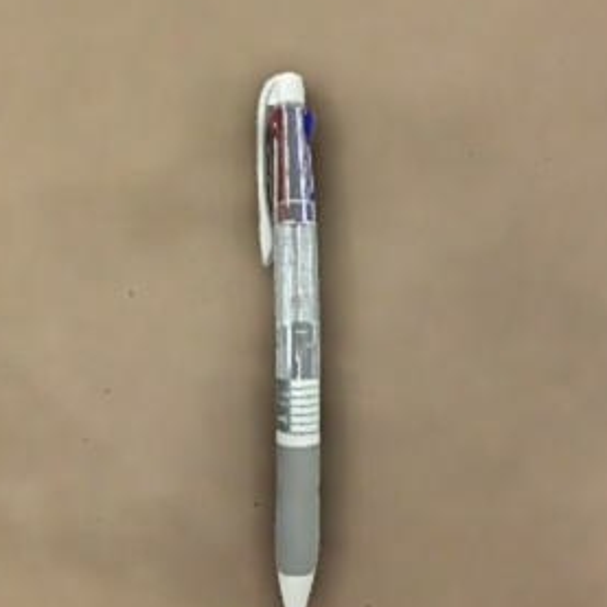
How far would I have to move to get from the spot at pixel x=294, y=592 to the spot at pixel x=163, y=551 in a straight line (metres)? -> approx. 0.039 m
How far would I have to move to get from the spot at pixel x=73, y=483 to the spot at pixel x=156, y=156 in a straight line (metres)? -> approx. 0.093 m
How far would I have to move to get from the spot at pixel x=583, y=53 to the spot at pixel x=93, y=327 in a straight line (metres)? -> approx. 0.163 m
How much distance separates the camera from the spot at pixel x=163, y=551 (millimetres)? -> approx. 139 mm
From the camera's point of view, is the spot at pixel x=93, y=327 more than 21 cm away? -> nope
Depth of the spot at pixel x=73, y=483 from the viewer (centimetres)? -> approx. 14.0 cm
